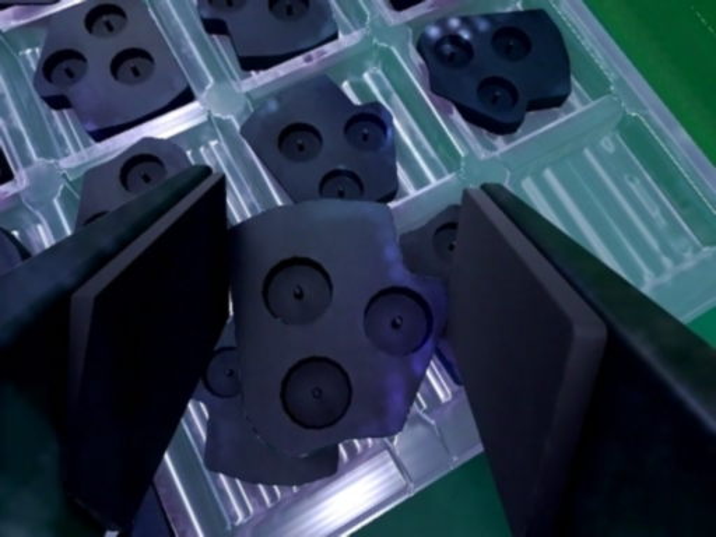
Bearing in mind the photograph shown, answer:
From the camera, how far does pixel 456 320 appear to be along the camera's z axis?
9.2 centimetres

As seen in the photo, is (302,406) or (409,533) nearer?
(302,406)

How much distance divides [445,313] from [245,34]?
0.118m

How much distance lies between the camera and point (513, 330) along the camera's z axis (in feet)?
0.203

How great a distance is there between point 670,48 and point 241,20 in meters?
0.151

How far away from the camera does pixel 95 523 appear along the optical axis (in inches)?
2.10

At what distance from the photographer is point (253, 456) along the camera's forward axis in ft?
0.428

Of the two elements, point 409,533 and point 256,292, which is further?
point 409,533

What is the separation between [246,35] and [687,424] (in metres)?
0.165

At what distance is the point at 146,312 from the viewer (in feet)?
0.189

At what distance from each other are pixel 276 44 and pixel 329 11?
0.83 inches

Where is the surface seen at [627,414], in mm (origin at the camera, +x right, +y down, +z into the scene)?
(22, 12, 42)

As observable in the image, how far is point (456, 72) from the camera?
0.165 metres

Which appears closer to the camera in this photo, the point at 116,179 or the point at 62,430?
the point at 62,430

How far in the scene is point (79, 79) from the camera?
0.162m

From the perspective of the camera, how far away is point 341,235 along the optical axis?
10.3 cm

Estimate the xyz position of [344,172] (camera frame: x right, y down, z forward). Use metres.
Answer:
(-0.004, -0.028, 0.155)
